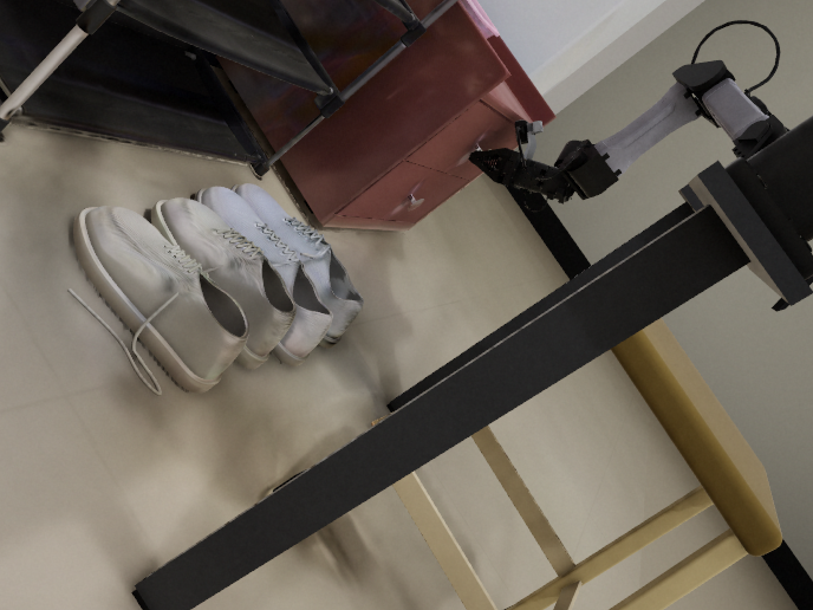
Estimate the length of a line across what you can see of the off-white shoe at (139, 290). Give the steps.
True size ≈ 23.1 cm
Edge pixels: (73, 224), (222, 373)
Apparent size = √((222 - 73)² + (373 - 224)²) = 211 px
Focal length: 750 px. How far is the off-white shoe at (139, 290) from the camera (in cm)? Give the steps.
Distance from the camera = focal length · true size / apparent size = 750 · 23.1 / 211 = 82.1 cm
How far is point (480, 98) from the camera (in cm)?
126.4
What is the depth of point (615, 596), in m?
1.573
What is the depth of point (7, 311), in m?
0.703
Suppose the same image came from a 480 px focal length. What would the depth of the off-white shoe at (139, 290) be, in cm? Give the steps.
Distance from the camera = focal length · true size / apparent size = 480 · 23.1 / 211 = 52.5 cm
